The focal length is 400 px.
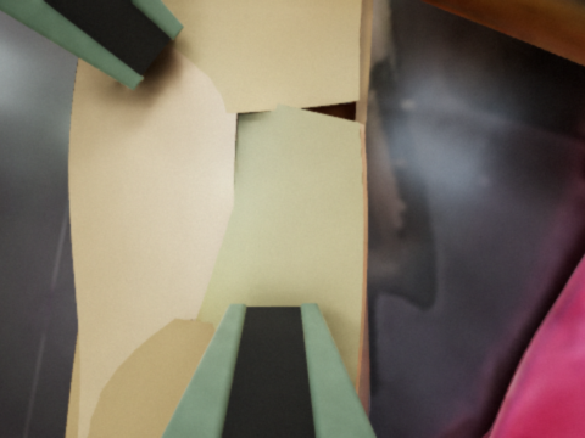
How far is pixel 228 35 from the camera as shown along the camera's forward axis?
0.12 meters

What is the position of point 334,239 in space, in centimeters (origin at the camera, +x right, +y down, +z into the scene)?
(1.1, 0.5, 10.2)

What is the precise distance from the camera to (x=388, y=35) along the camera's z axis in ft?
0.74

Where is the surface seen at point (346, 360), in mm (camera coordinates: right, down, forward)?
(14, 36, 101)

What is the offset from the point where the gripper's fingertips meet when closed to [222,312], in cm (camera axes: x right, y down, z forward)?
(-1.6, -0.6, 1.5)

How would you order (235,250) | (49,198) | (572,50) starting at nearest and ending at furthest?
(235,250), (572,50), (49,198)

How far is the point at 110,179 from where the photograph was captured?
0.396 feet

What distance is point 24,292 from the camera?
0.28 meters

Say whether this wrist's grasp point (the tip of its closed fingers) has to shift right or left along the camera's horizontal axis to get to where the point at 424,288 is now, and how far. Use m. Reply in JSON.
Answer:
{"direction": "right", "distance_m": 0.076}

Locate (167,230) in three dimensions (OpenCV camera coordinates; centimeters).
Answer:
(-3.8, 0.4, 11.8)

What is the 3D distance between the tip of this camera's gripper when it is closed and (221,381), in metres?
0.03

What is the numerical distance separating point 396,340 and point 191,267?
0.14m

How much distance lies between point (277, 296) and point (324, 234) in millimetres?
22

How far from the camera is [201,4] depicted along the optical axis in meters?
0.12

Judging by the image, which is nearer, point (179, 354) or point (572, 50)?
point (179, 354)

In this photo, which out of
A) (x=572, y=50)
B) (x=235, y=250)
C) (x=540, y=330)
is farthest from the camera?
(x=540, y=330)

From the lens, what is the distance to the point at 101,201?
4.78 inches

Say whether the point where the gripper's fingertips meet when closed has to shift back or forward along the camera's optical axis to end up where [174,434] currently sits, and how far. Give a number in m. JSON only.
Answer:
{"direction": "back", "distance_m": 0.044}

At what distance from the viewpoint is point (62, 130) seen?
28.2 centimetres

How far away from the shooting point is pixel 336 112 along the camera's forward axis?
0.22 metres

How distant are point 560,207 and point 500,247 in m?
0.03

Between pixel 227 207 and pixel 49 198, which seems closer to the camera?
pixel 227 207

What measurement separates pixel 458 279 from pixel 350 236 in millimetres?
135

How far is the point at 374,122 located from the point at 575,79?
99 mm

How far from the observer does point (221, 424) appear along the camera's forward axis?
0.195 ft

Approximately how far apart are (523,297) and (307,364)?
0.17 m

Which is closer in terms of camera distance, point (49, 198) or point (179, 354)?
point (179, 354)
